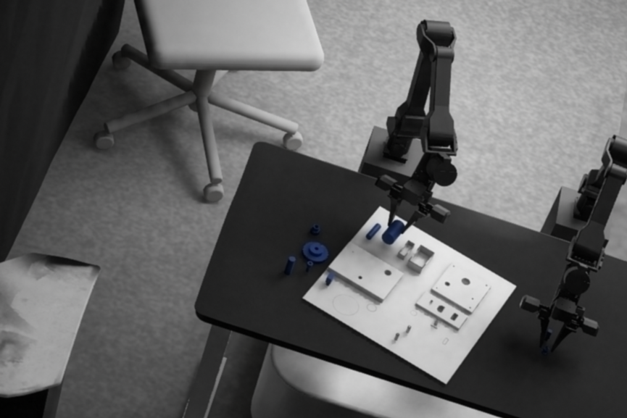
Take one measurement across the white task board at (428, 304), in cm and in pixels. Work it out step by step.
Actual size ≈ 38.1 cm
Edges: (340, 251), (481, 336)
Apparent size = √((481 - 340)² + (336 - 251)²) = 165 px
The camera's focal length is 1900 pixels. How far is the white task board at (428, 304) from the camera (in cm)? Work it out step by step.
Distance = focal length · actual size / apparent size = 1900 · 38.1 / 165 = 438.7 cm
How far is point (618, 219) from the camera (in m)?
6.104
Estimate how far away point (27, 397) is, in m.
4.376
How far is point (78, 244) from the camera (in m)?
5.452
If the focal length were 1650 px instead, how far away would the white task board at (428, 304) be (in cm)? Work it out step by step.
Distance = focal length · actual size / apparent size = 1650 · 38.1 / 165 = 381.0 cm
